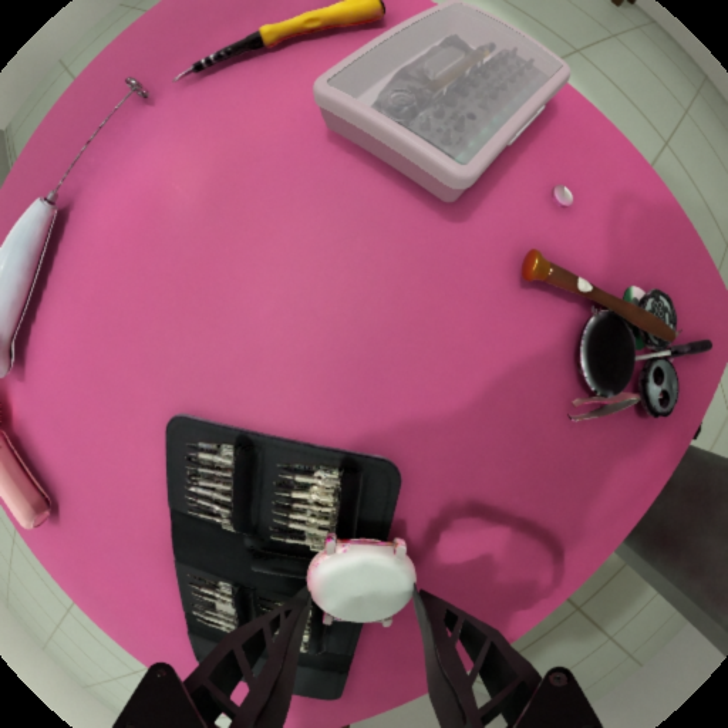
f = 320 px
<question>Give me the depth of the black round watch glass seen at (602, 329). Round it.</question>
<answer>The depth is 5 in.</answer>
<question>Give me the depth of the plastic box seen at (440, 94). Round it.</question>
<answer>The depth is 3 in.</answer>
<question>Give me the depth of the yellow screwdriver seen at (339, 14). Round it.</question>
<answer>The depth is 4 in.</answer>
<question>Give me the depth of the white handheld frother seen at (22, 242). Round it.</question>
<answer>The depth is 4 in.</answer>
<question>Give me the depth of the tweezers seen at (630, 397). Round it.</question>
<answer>The depth is 5 in.</answer>
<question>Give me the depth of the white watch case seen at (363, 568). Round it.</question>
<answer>The depth is 4 in.</answer>
